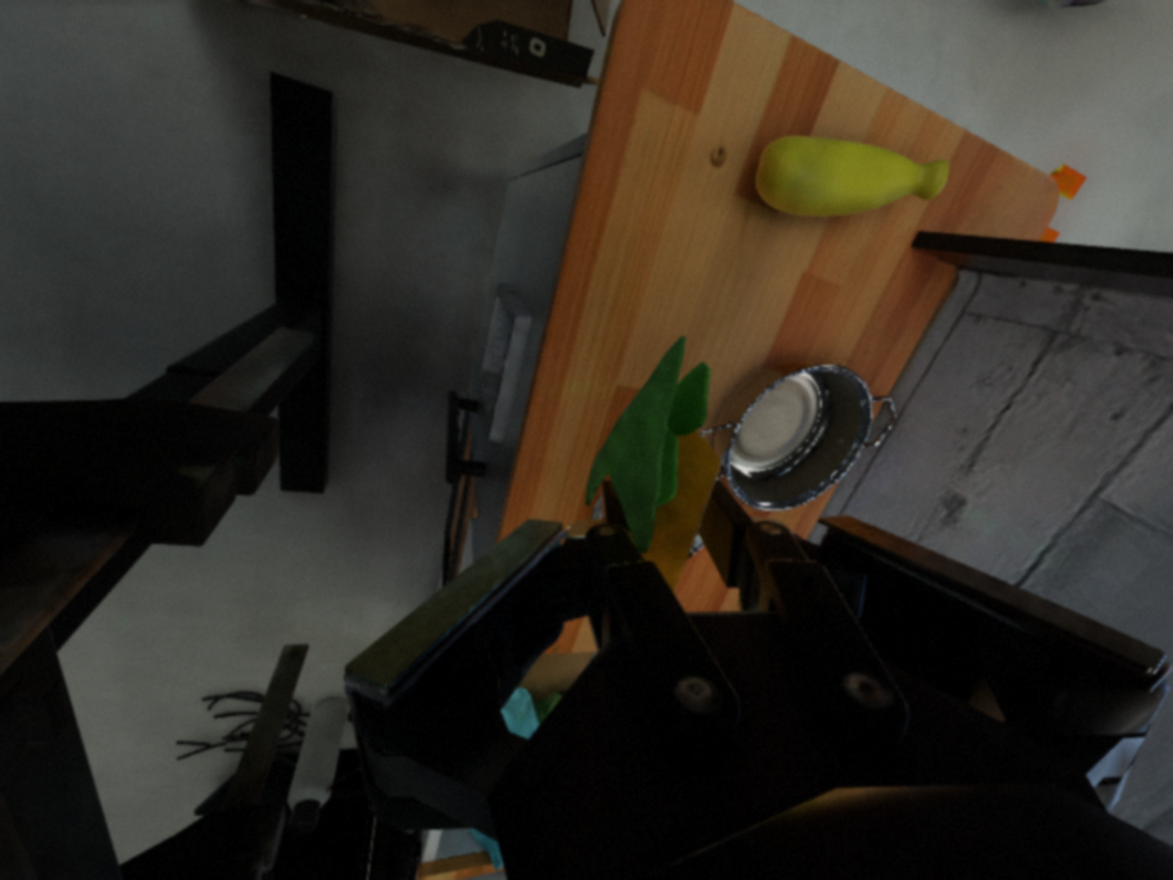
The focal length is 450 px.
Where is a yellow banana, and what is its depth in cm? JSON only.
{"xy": [860, 188], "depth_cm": 21.1}
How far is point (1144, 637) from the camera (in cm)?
19.9
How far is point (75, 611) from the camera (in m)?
0.25
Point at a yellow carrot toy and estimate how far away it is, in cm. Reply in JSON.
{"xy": [660, 515], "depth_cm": 13.9}
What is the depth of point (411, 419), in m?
0.82
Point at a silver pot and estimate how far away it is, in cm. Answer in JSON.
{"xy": [825, 422], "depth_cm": 30.5}
